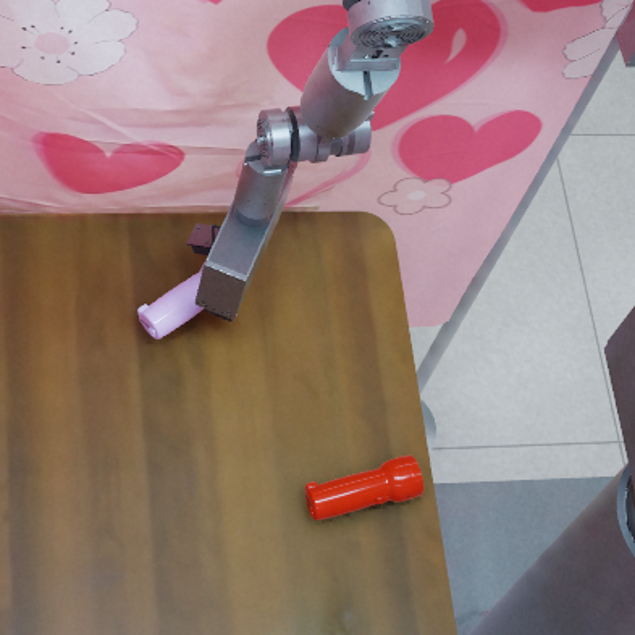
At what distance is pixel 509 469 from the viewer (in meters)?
2.543

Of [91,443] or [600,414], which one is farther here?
[600,414]

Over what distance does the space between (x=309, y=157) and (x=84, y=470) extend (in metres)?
0.418

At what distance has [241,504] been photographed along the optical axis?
1636mm

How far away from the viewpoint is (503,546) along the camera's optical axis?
202.9 centimetres

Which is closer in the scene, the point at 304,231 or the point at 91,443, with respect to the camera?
the point at 91,443

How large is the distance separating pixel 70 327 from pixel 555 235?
1.280 metres

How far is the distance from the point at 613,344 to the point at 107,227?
2.062 ft

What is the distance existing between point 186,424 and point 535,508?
592 millimetres

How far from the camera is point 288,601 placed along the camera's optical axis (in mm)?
1598

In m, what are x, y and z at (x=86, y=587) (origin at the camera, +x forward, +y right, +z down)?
(1.566, -0.228, 0.266)

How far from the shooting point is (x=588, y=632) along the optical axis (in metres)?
1.527

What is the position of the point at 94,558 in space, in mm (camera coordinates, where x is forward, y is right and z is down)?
(1581, -222, 240)

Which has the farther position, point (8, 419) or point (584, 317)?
point (584, 317)

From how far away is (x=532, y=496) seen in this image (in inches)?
81.43

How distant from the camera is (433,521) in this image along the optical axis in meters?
1.668

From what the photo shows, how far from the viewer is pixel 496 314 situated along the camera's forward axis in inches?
105.21

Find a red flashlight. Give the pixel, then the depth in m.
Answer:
(357, 496), 1.627 m
